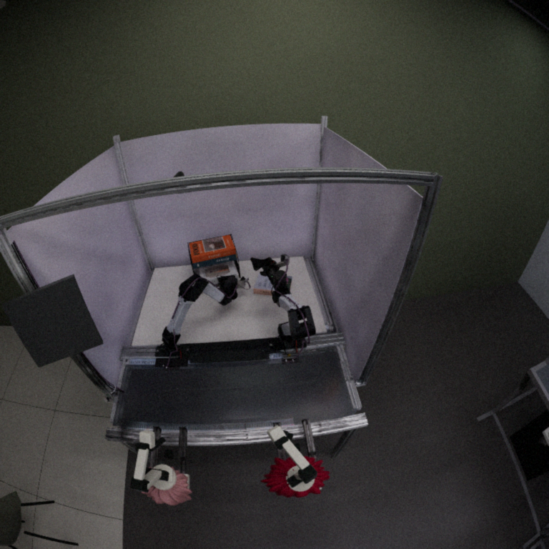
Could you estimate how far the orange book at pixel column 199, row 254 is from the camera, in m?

1.63m

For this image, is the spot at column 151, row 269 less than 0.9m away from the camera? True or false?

False

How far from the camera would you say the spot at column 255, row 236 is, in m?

1.94m

